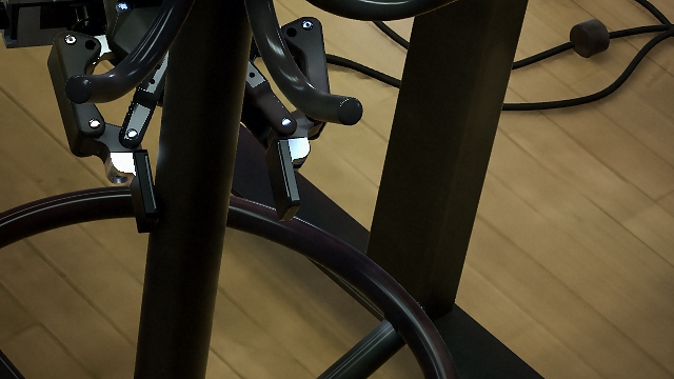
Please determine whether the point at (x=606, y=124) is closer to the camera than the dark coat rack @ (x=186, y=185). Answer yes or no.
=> no
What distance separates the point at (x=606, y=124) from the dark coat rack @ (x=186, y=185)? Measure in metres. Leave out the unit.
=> 1.49
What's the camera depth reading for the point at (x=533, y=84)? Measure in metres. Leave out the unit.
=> 2.65
